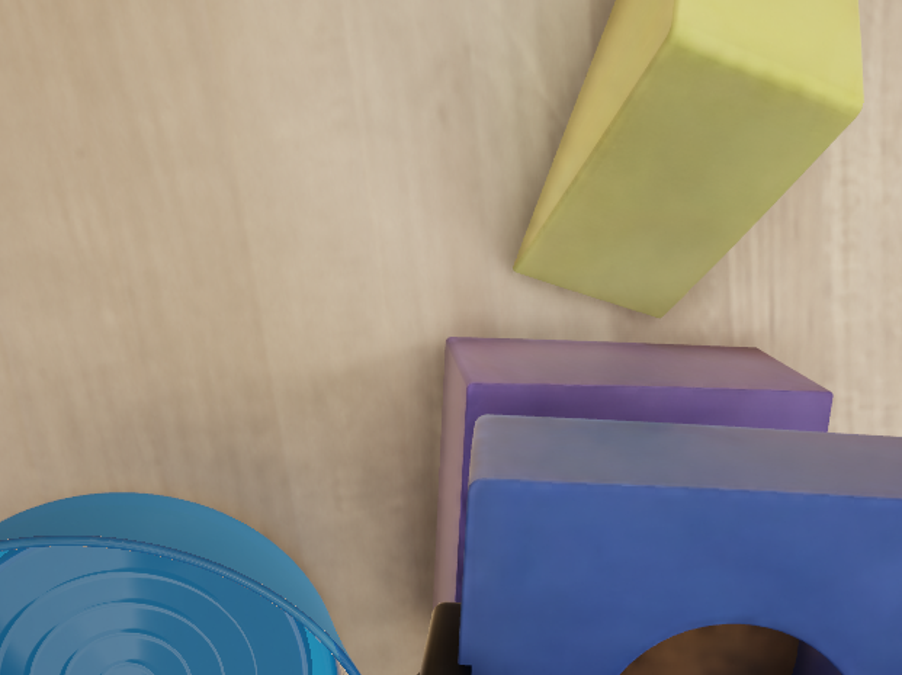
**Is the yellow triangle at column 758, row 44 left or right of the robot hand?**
Right.

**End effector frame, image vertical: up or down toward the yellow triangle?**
Up.

